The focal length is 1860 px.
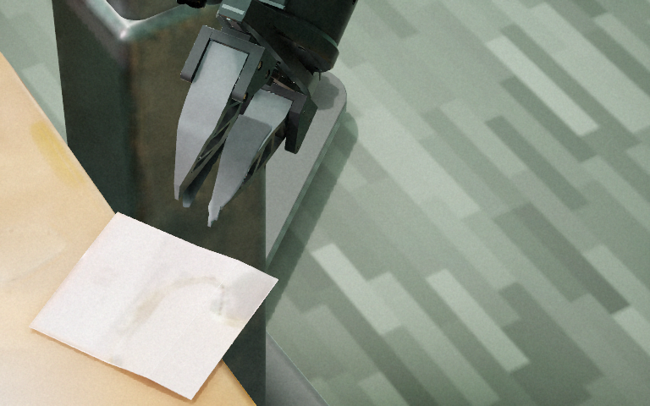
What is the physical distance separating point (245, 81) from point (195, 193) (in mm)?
71

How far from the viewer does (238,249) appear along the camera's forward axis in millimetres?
1466

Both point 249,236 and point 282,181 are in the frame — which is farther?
point 282,181

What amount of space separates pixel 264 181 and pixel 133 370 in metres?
0.439

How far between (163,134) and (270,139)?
0.250 metres

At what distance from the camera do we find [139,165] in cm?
133.7

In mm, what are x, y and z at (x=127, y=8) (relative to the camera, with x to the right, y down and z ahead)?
(-133, -130, 1249)

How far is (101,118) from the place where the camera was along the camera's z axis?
4.418 feet

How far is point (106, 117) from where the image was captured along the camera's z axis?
1336 mm

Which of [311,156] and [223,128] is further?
[311,156]

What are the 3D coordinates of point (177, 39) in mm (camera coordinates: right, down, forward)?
(-101, -112, 1273)

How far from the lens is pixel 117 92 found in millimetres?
1295

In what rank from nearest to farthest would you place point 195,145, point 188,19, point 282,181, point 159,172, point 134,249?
point 195,145
point 134,249
point 188,19
point 159,172
point 282,181

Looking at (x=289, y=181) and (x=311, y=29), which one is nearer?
(x=311, y=29)

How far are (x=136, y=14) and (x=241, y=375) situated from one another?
0.434 meters

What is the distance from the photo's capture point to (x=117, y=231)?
42.75 inches

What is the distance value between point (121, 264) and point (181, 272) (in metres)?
0.035

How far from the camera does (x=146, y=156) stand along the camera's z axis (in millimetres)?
1332

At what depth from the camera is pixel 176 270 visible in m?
1.066

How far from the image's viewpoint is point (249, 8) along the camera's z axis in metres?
0.993

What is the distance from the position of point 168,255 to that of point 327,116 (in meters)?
0.966

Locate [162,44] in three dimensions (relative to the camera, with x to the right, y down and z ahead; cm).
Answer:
(-11.1, -10.8, 126.8)

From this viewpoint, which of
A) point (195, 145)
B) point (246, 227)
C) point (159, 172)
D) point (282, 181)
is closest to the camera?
point (195, 145)
